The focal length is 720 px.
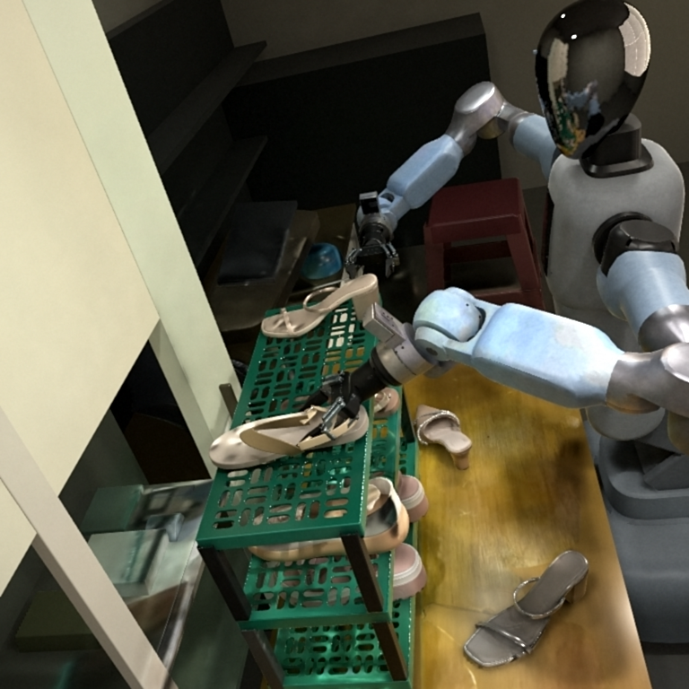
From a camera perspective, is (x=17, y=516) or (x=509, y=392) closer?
(x=17, y=516)

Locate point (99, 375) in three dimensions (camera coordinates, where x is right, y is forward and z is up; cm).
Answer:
(-34.6, 101.3, -4.4)

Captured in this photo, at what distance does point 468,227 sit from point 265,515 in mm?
1738

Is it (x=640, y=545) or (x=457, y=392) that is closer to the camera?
(x=640, y=545)

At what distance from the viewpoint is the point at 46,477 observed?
87.0cm

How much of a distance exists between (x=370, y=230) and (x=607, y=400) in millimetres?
834

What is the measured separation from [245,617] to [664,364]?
71.6 cm

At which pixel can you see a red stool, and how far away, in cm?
(507,211), 252.0 cm

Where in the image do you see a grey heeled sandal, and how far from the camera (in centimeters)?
(547, 596), 126.7 centimeters

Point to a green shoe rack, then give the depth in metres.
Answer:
[285, 621], 1.109 metres

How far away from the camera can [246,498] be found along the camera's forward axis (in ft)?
3.50

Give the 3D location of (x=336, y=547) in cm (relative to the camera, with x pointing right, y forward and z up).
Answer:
(-1.2, 116.2, -32.9)

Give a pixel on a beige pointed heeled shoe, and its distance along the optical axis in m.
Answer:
(435, 428), 1.752 m

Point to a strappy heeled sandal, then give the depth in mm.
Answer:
(277, 325), 1432 mm

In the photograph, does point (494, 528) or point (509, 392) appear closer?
point (494, 528)

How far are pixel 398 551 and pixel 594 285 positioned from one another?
587mm

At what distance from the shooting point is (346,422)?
41.79 inches

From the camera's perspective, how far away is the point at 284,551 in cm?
117.9

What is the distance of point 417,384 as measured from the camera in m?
1.93

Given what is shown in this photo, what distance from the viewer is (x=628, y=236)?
1.06m

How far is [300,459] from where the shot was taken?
3.636 feet

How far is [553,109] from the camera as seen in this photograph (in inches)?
45.29
